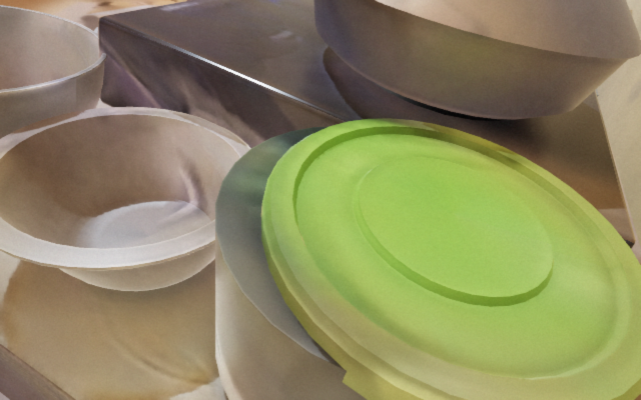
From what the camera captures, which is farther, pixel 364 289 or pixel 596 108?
pixel 596 108

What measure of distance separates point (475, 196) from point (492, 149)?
5.1 cm

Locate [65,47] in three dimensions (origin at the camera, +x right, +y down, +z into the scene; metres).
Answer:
(-0.236, -0.141, 0.354)

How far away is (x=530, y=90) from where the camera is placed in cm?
22.8

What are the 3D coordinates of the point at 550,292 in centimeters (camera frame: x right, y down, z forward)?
(8.5, 3.4, 14.2)

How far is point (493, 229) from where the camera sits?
0.526 feet

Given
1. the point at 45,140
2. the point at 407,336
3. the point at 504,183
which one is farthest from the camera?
the point at 45,140

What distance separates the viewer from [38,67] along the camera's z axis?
361 millimetres

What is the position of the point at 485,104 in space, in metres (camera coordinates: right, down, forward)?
(0.102, -0.059, 0.237)

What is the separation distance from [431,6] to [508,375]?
0.18 meters

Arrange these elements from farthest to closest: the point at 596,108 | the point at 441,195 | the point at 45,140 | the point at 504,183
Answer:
the point at 596,108, the point at 45,140, the point at 504,183, the point at 441,195

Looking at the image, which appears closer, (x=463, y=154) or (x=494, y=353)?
(x=494, y=353)

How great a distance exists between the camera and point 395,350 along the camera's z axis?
0.11 m

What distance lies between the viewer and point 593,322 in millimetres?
135

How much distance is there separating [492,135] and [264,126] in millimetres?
162

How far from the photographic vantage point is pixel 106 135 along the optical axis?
0.28 meters

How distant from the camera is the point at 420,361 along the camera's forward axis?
108 millimetres

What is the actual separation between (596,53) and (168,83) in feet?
0.93

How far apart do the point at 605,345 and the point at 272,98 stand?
21.9 centimetres

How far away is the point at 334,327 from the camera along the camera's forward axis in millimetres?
112

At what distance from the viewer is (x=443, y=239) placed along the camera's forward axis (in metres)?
0.15

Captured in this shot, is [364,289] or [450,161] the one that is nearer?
[364,289]

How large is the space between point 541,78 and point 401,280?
0.541 ft
